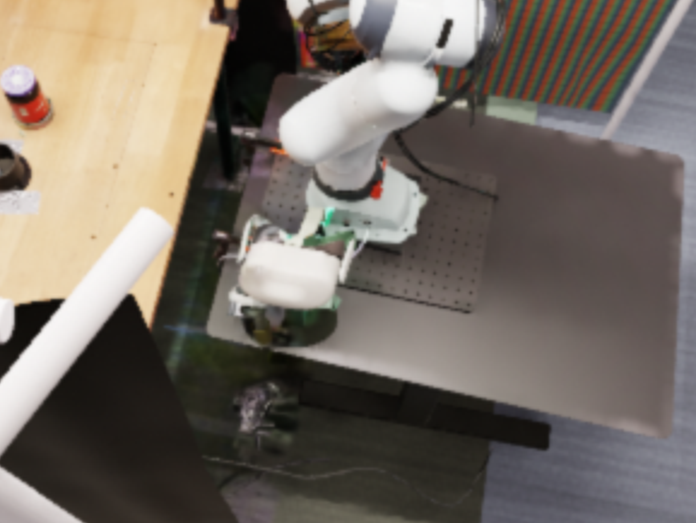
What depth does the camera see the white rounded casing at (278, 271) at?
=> 1.71 m
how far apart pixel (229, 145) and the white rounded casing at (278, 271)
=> 1.12 m
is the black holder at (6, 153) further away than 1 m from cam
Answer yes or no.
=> yes
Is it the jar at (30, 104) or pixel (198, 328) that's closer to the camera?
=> the jar at (30, 104)
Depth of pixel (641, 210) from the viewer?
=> 2.05 m
